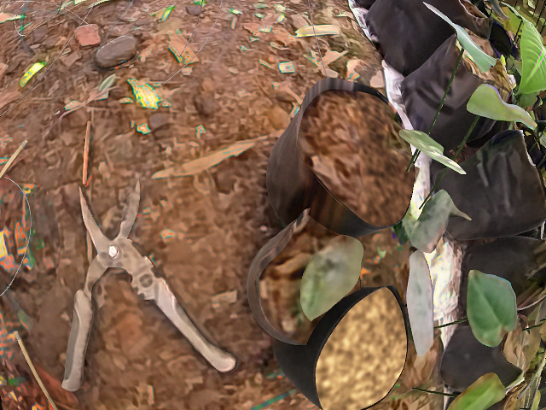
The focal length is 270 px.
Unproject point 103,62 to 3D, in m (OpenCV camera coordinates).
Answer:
(-0.189, -0.158, 0.227)

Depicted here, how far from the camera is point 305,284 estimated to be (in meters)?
0.16

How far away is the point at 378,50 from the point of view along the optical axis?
33.6 centimetres

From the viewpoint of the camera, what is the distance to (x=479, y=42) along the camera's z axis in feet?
0.73

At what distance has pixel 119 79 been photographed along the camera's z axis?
234 mm

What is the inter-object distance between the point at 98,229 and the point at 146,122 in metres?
0.11

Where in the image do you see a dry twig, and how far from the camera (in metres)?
[89,127], 0.212 metres

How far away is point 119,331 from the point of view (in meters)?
0.19

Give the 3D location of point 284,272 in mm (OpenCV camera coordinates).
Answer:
(7, 43, 167)

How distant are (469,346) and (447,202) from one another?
0.690 ft

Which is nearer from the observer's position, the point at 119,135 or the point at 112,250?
the point at 112,250

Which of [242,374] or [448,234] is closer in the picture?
[242,374]

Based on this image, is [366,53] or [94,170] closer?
[94,170]

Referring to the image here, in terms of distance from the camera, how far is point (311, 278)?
0.535ft

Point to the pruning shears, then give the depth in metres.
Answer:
[79, 334], 0.163 metres

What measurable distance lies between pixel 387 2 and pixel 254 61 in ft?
0.71

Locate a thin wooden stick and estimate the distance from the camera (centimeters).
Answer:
[36, 374], 14.1 centimeters

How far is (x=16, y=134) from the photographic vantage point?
0.19 m

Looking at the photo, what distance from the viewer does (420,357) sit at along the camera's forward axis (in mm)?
244

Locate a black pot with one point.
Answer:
[359,366]

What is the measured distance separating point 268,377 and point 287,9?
0.48 metres
